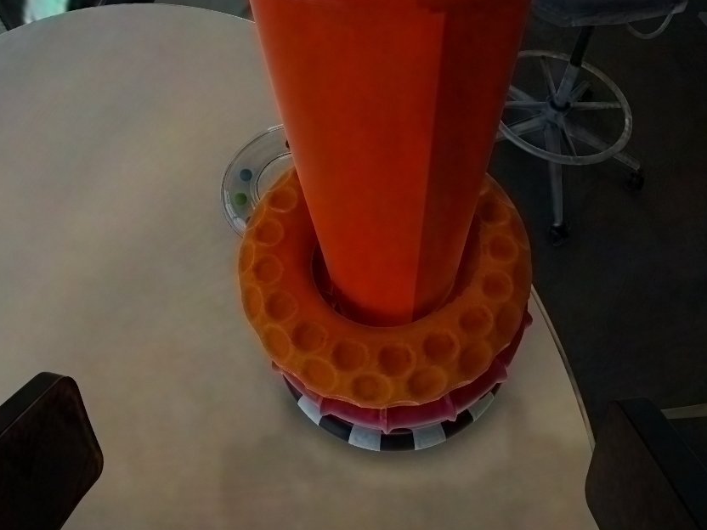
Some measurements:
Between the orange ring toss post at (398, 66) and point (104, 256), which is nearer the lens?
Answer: The orange ring toss post at (398, 66) is nearer.
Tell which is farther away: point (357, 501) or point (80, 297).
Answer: Point (80, 297) is further.
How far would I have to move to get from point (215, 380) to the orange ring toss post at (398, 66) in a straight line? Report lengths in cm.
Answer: 20.4 cm
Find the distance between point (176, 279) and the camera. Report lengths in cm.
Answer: Its depth is about 24.7 cm.
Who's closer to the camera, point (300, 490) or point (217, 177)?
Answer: It looks like point (300, 490) is nearer.
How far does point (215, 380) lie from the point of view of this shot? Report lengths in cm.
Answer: 22.2 cm, roughly.
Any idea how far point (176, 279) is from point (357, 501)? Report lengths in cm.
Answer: Somewhere around 14.7 cm.
